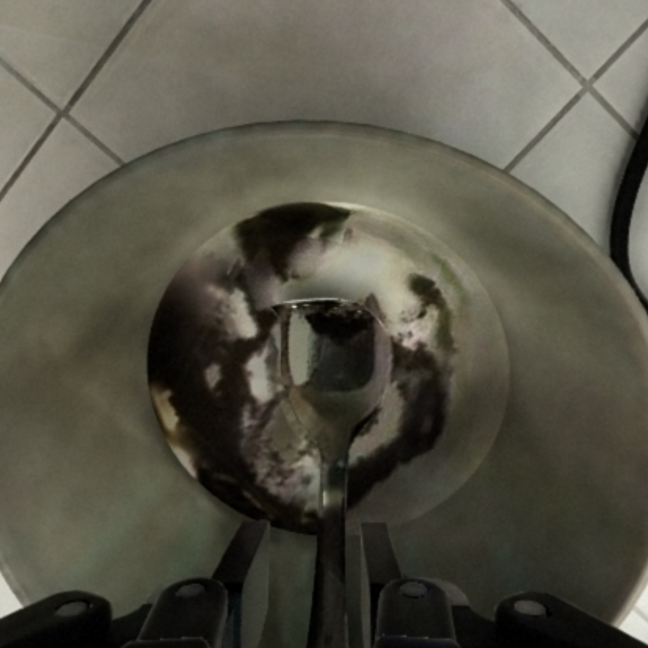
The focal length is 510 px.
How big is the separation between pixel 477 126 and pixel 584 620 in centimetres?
12.3

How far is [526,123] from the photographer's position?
0.144 meters

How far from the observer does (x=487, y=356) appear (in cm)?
15.9

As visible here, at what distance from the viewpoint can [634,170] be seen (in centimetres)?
14.3

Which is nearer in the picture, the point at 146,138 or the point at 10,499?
the point at 10,499

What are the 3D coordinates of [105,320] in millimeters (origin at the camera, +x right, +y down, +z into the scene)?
(-56, -2, 132)

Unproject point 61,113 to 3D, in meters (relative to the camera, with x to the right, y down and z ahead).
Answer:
(-0.080, -0.065, 0.152)

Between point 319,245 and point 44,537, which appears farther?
point 319,245

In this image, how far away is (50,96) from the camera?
15.0 centimetres

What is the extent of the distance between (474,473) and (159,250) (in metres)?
0.116

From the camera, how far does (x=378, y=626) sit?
0.269 feet

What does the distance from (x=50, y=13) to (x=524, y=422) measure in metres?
0.182

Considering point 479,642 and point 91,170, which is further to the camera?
point 91,170

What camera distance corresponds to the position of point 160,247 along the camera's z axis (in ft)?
0.421

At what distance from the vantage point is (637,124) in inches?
5.63

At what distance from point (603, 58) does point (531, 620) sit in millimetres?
143

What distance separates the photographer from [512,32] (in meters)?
0.137
